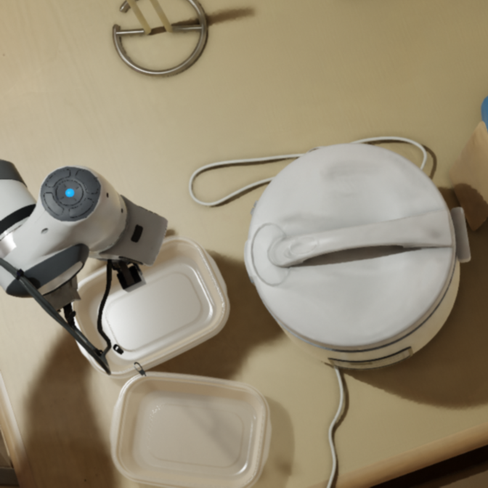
Query: Estimate the white rice cooker at x=368, y=300's real width, not how big it looks in the image. A rough figure will do. Say it as you would aloud.
Result: one foot
